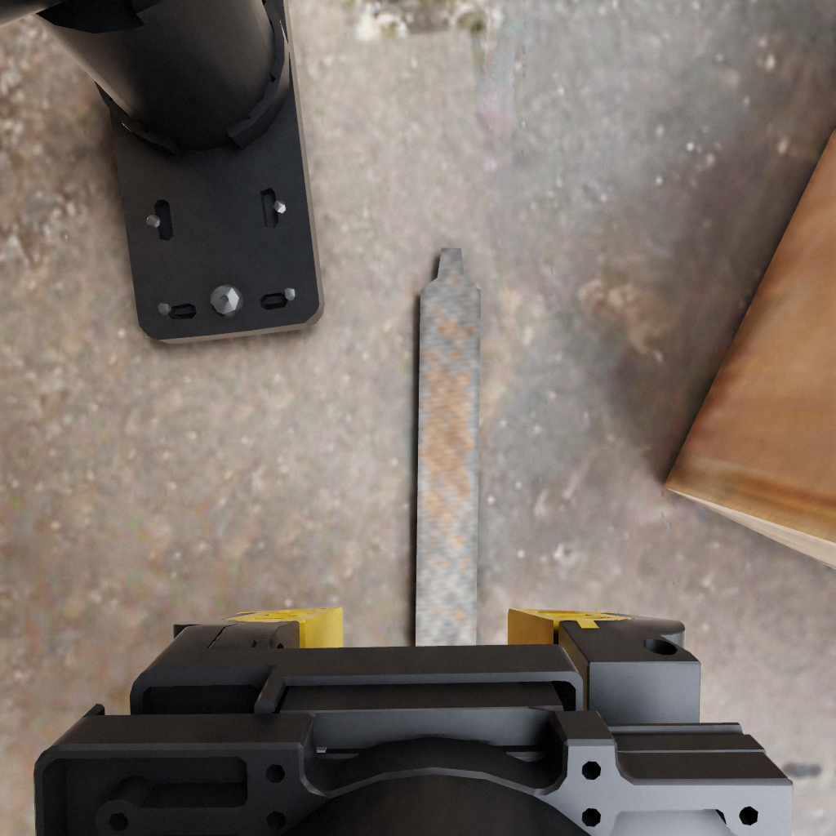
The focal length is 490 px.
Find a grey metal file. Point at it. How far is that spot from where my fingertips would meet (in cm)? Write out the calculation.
Where the fingertips would meet: pixel (425, 632), depth ~ 16.1 cm
Grey metal file: pixel (435, 609), depth ~ 20.1 cm
Forward = object depth - fingertip depth = 20.1 - 16.1 = 4.0 cm
Right of the fingertips ~ 0.5 cm
Down from the fingertips ~ 0.8 cm
Distance = sqrt(forward**2 + right**2 + down**2) = sqrt(4.0**2 + 0.5**2 + 0.8**2) = 4.1 cm
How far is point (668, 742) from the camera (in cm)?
6.9
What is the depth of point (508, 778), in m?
0.06
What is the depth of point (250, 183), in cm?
18.4
